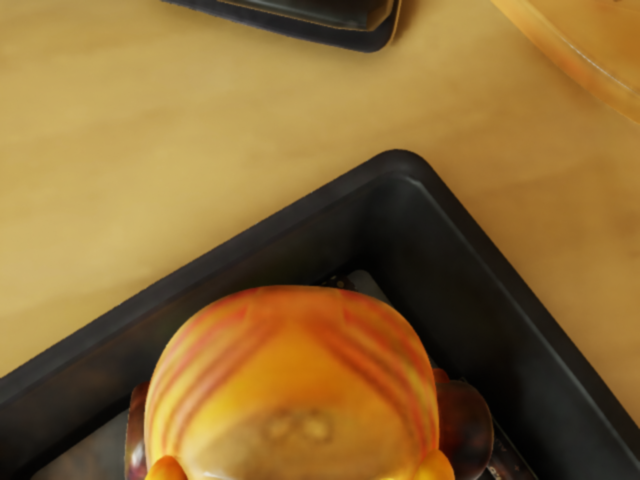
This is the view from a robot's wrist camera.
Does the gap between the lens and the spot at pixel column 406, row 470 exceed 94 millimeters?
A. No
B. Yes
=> B.
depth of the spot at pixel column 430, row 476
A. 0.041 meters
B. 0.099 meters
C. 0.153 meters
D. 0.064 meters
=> C.
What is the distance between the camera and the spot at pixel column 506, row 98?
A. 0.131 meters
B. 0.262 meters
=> B.
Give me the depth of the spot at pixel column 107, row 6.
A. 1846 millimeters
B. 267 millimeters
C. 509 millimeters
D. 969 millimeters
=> B.
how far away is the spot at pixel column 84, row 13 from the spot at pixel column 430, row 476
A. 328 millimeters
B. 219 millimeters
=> B.
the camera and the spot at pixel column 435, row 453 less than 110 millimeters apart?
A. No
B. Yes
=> A.
